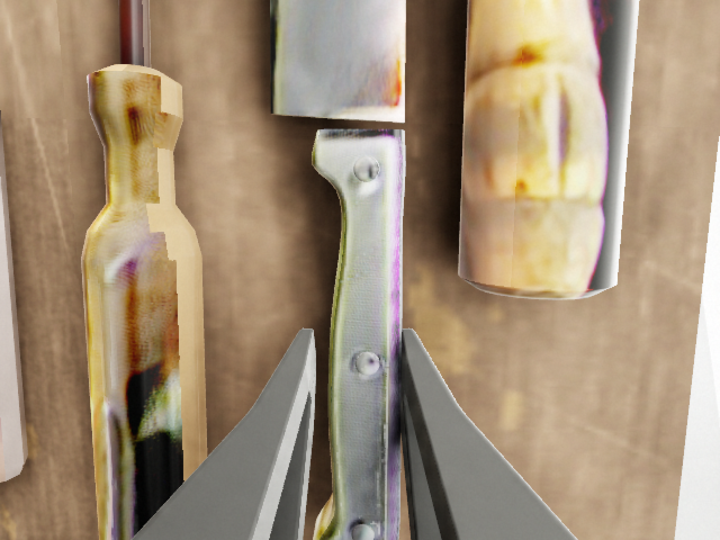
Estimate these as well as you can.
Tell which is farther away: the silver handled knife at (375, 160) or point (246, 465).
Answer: the silver handled knife at (375, 160)
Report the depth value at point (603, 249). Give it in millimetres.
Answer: 101 millimetres
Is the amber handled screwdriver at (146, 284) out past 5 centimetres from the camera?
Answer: yes
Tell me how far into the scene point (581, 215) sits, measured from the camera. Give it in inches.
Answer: 3.9 inches
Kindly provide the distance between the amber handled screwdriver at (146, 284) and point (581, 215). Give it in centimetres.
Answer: 9.7 centimetres
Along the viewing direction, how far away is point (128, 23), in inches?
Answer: 4.4 inches
